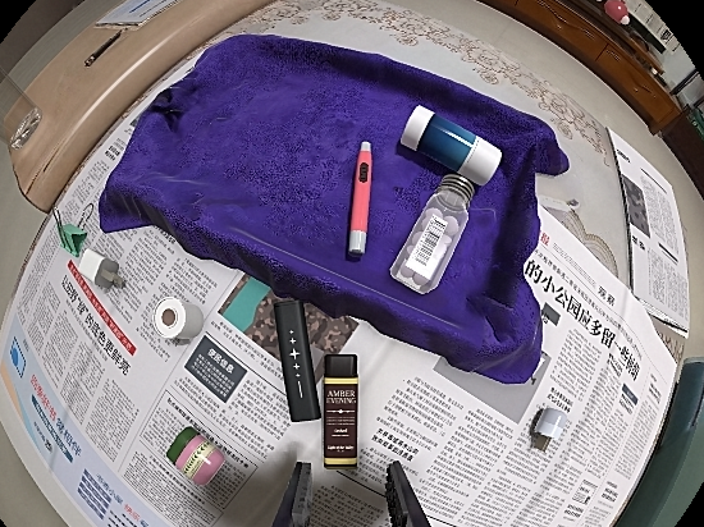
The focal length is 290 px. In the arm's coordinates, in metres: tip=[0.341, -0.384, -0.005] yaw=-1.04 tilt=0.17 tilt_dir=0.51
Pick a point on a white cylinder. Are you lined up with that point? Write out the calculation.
White cylinder: at (178, 312)
Spot straight below the gripper: (345, 447)
Error right in the image: about -0.112 m
Error up in the image: about 0.088 m
Image right, in the arm's axes = (cos(yaw), sin(yaw)) = (cos(-1.04), sin(-1.04)) = (0.506, -0.862)
Image up, in the arm's axes = (-sin(yaw), cos(yaw)) = (0.862, 0.506)
Move = error right * image right + error up * image up = -0.112 * (0.506, -0.862) + 0.088 * (0.862, 0.506) = (0.019, 0.141) m
New position = tip + move = (0.341, -0.384) + (0.019, 0.141) = (0.360, -0.243) m
Distance to move = sqrt(0.019^2 + 0.141^2) = 0.142 m
Lined up (within 0.02 m)? 0.142 >= 0.02, so no
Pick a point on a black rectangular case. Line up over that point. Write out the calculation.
Black rectangular case: at (304, 376)
Spot straight below the gripper: (345, 447)
Error right in the image: about -0.028 m
Error up in the image: about 0.050 m
Image right, in the arm's axes = (cos(yaw), sin(yaw)) = (cos(-1.04), sin(-1.04)) = (0.506, -0.862)
Image up, in the arm's axes = (-sin(yaw), cos(yaw)) = (0.862, 0.506)
Move = error right * image right + error up * image up = -0.028 * (0.506, -0.862) + 0.050 * (0.862, 0.506) = (0.029, 0.049) m
New position = tip + move = (0.341, -0.384) + (0.029, 0.049) = (0.370, -0.335) m
Distance to move = sqrt(0.029^2 + 0.049^2) = 0.057 m
Already lined up (within 0.02 m)? 0.057 >= 0.02, so no
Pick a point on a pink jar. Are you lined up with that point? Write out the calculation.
Pink jar: at (195, 458)
Spot straight below the gripper: (345, 447)
Error right in the image: about -0.104 m
Error up in the image: about -0.014 m
Image right, in the arm's axes = (cos(yaw), sin(yaw)) = (cos(-1.04), sin(-1.04)) = (0.506, -0.862)
Image up, in the arm's axes = (-sin(yaw), cos(yaw)) = (0.862, 0.506)
Move = error right * image right + error up * image up = -0.104 * (0.506, -0.862) + (-0.014) * (0.862, 0.506) = (-0.065, 0.083) m
New position = tip + move = (0.341, -0.384) + (-0.065, 0.083) = (0.276, -0.301) m
Distance to move = sqrt((-0.065)^2 + 0.083^2) = 0.105 m
Lined up (within 0.02 m)? 0.105 >= 0.02, so no
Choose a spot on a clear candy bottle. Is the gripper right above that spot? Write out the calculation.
Clear candy bottle: at (437, 238)
Spot straight below the gripper: (345, 447)
Error right in the image: about 0.056 m
Error up in the image: about 0.134 m
Image right, in the arm's axes = (cos(yaw), sin(yaw)) = (cos(-1.04), sin(-1.04)) = (0.506, -0.862)
Image up, in the arm's axes = (-sin(yaw), cos(yaw)) = (0.862, 0.506)
Move = error right * image right + error up * image up = 0.056 * (0.506, -0.862) + 0.134 * (0.862, 0.506) = (0.144, 0.020) m
New position = tip + move = (0.341, -0.384) + (0.144, 0.020) = (0.485, -0.364) m
Distance to move = sqrt(0.144^2 + 0.020^2) = 0.145 m
Lined up (within 0.02 m)? 0.145 >= 0.02, so no
